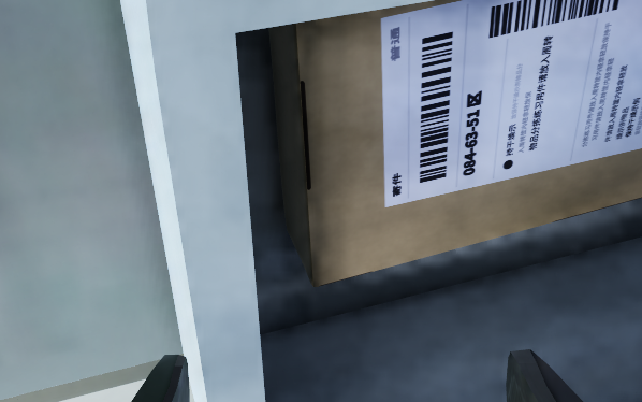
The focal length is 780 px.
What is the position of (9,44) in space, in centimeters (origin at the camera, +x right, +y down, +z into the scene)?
(-9.1, -4.6, 22.6)

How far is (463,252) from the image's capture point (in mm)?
345

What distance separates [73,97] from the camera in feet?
0.797

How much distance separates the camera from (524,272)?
1.191 ft

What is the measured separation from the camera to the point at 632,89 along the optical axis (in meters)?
0.268

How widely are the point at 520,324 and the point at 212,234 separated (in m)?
0.202

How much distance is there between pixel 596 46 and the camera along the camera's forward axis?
251 millimetres

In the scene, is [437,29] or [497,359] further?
[497,359]

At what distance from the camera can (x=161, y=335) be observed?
321 mm

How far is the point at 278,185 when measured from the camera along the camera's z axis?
28.7 centimetres

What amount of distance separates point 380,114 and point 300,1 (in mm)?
95

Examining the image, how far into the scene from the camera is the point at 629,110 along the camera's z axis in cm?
27.4

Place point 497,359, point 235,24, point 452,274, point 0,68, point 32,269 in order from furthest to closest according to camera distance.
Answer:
point 452,274 > point 497,359 > point 32,269 > point 0,68 > point 235,24

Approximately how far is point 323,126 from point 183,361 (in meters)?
0.100

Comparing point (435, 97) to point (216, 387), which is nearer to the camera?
point (216, 387)

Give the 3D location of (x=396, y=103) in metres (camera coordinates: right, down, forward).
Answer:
(0.023, -0.030, 0.238)

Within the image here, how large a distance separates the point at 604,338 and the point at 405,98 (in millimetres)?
161

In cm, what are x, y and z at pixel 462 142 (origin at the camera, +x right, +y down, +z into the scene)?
(4.6, -1.9, 25.7)

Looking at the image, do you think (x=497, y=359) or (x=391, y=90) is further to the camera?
(x=497, y=359)

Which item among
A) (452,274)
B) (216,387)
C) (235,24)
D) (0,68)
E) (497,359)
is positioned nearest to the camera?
(235,24)

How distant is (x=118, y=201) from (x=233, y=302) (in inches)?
3.89

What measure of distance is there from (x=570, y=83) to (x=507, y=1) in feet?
0.145

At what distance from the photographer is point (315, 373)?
31.9 centimetres
